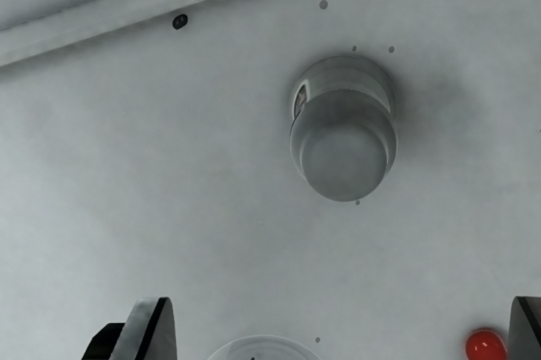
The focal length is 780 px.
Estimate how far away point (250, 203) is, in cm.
33.5
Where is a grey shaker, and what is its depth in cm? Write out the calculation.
Location: (324, 113)
Endpoints: (290, 129), (396, 127)
Apparent span = √((396 - 290)² + (129 - 127)²) = 106 px
True span ≈ 3.7 cm
Depth = focal length × true span / apparent span = 780 × 3.7 / 106 = 27.2 cm
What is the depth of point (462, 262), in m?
0.345
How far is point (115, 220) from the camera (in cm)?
33.8
